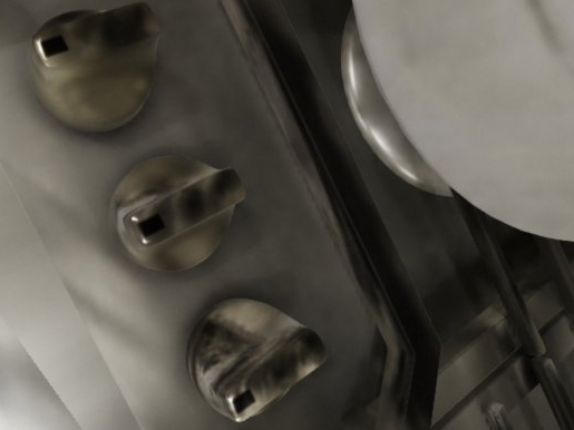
Q1. Would you mind estimating how wide the stove knob at (149, 216) is?
A1. I'd estimate 4.4 cm.

Q2. i need the depth for the stove knob at (149, 216)
A2. I'd estimate 15.7 cm.

